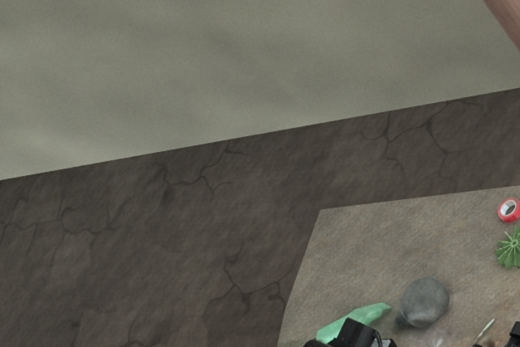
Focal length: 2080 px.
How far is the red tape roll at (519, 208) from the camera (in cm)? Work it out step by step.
Physical size ≈ 5.5 cm
Edges: (501, 218), (519, 201)
Size in pixels = √((519 - 501)² + (218 - 201)²) = 25 px
Depth = focal length × physical size / size in pixels = 2080 × 5.5 / 25 = 457.6 cm
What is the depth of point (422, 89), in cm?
599.3
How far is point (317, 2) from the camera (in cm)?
573.8
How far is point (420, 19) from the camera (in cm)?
568.7
